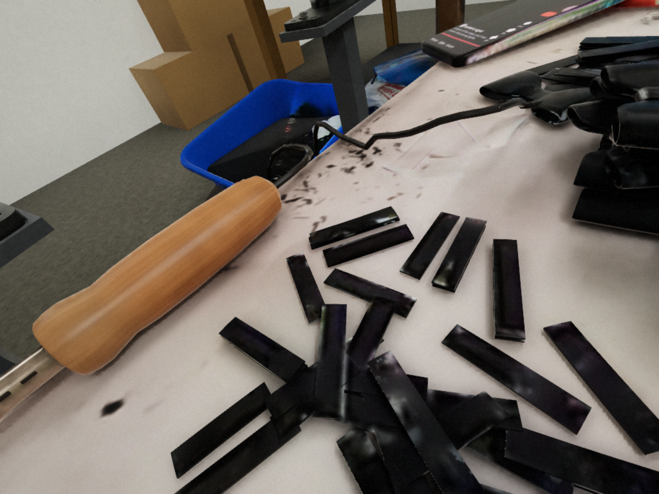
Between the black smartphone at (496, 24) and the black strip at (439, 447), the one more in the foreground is the black strip.
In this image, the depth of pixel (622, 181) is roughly one hundred fourteen millimetres.
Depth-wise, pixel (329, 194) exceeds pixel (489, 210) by thirty-eight millimetres.
